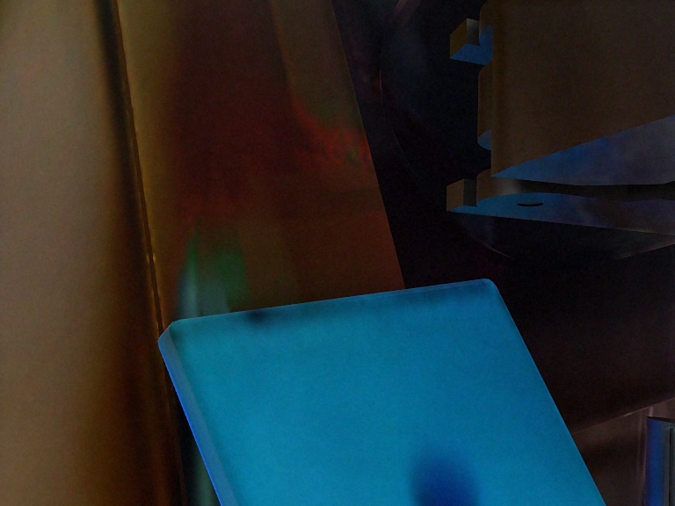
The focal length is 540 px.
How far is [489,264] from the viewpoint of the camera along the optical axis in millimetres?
222

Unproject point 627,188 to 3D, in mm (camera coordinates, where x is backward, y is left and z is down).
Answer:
(-62, -33, -7)

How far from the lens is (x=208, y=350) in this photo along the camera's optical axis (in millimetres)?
110

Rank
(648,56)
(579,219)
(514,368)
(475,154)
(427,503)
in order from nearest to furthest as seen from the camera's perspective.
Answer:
(648,56) → (579,219) → (427,503) → (514,368) → (475,154)

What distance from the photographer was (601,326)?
23.8 centimetres

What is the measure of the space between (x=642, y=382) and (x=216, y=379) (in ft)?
0.678

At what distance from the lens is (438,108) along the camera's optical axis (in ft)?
0.603

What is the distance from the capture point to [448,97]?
0.585 ft

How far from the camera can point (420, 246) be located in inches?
8.25

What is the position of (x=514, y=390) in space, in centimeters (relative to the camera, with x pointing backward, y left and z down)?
(-13.9, -4.5, 3.5)

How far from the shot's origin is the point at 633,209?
6.5 cm

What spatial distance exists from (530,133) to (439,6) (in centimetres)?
14.5

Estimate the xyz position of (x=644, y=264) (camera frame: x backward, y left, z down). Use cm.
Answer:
(-26.3, -14.9, 0.6)

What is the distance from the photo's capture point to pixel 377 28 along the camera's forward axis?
0.234m

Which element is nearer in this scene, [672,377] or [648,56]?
[648,56]

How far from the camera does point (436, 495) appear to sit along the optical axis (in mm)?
121

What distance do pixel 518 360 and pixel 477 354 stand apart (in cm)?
1.3

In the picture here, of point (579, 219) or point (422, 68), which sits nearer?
point (579, 219)

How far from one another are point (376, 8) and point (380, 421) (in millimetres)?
187

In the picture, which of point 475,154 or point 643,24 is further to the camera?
point 475,154

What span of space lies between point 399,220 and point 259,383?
0.366ft

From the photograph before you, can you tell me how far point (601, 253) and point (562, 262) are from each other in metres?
0.016

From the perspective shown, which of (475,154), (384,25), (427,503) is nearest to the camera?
(427,503)
